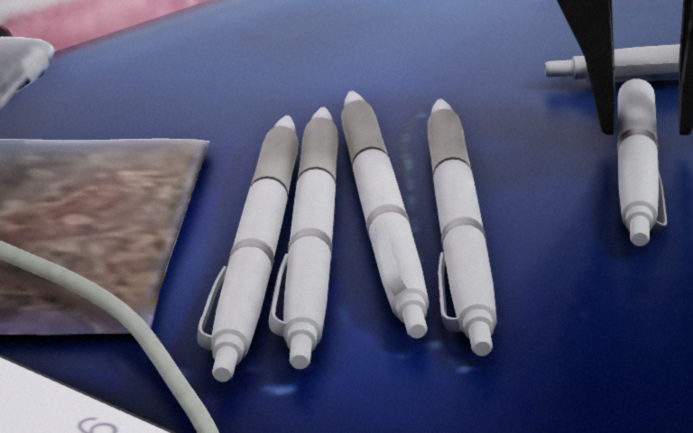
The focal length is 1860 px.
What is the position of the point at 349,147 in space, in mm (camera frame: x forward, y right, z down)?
(557, 1, -21)

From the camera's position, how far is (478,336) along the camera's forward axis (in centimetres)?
45.5

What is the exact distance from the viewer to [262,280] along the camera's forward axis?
0.484 m

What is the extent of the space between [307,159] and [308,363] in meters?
0.104

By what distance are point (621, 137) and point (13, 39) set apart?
7.59 inches

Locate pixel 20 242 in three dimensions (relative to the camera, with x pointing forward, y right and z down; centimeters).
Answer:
(51.7, -9.1, 0.7)

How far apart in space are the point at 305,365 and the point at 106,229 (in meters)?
0.096

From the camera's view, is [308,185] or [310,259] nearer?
[310,259]

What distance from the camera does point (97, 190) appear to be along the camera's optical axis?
1.784 feet

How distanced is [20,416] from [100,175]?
5.29 inches

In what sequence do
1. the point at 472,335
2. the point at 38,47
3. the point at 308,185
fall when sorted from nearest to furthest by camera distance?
the point at 472,335 → the point at 308,185 → the point at 38,47

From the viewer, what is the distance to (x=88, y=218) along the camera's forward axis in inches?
20.79

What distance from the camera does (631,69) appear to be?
0.599m

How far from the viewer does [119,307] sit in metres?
0.476

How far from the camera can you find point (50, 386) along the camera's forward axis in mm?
443

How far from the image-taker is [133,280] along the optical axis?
19.58 inches

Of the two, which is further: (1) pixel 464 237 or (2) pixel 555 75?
(2) pixel 555 75
